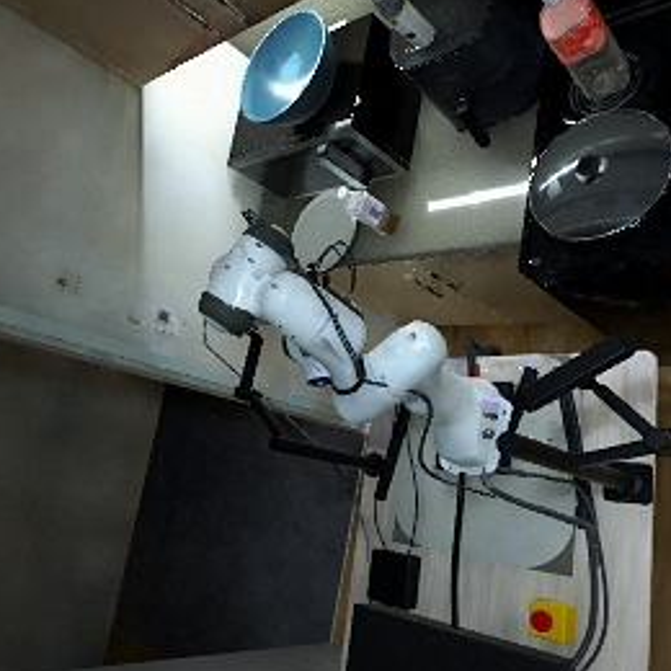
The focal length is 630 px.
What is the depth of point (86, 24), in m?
1.452
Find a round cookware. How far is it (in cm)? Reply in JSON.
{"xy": [581, 166], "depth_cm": 118.9}
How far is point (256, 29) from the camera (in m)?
1.809
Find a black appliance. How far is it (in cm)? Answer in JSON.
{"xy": [520, 89], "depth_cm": 143.4}
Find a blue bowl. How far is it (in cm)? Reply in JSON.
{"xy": [277, 73], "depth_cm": 169.3}
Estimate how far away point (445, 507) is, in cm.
146.8
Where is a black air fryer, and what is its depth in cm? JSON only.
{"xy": [489, 32], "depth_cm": 131.0}
